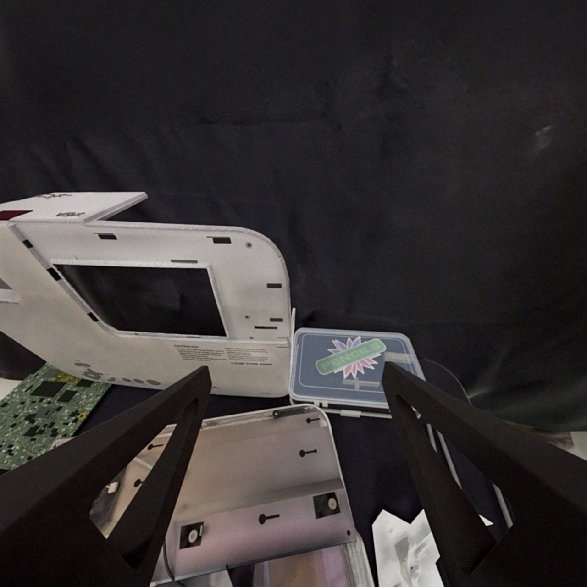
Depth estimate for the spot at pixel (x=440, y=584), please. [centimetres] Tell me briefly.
17.3cm from the camera.
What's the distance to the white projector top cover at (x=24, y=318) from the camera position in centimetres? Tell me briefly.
About 20.7cm from the camera.
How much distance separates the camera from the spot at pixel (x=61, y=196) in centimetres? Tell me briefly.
I'd say 18.1cm.
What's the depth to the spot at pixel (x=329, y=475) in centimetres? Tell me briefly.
Depth: 18.6cm.
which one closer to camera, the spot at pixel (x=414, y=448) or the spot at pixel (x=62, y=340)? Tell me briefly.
The closer one is the spot at pixel (x=414, y=448).
